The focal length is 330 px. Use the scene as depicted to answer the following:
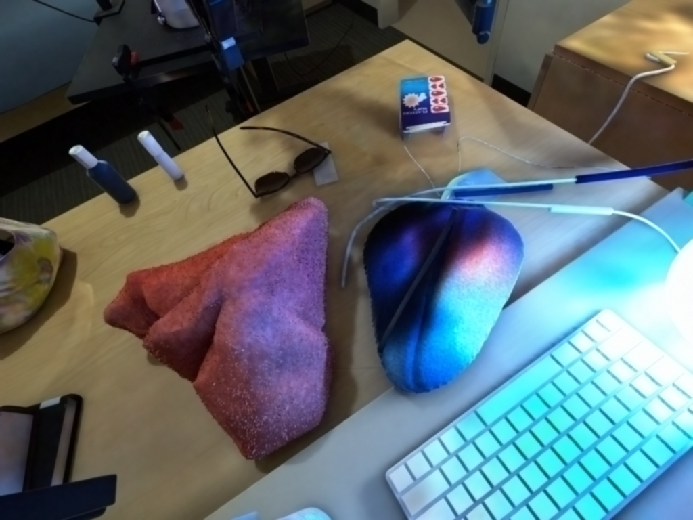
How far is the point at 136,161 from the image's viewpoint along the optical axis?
73.38 inches

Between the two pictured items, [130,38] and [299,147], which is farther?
[130,38]

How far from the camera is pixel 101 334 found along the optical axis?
17.35 inches

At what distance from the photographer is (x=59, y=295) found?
0.486 m

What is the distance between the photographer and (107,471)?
352 millimetres

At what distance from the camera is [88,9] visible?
145.9 cm

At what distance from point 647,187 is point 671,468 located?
12.87 inches

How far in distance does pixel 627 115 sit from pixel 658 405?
602mm

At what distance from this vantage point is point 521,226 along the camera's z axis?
42.5 centimetres

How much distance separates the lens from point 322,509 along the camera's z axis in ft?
0.974

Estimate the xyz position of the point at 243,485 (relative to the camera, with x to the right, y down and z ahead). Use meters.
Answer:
(-0.101, 0.221, 0.326)

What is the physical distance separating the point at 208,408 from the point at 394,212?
11.65 inches

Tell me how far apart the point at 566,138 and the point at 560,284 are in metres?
0.253

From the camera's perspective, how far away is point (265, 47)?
2.264 ft

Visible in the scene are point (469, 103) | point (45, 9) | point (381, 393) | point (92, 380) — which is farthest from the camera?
point (45, 9)

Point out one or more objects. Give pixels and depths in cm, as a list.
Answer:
- red orange towel (246, 284): 27.7 cm
- plaster box (415, 117): 50.9 cm
- blue pouch (422, 343): 31.3 cm
- black book (57, 420): 36.6 cm

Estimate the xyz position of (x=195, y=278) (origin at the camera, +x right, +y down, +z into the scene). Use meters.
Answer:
(-0.156, 0.019, 0.343)

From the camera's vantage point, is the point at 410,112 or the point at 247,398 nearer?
the point at 247,398
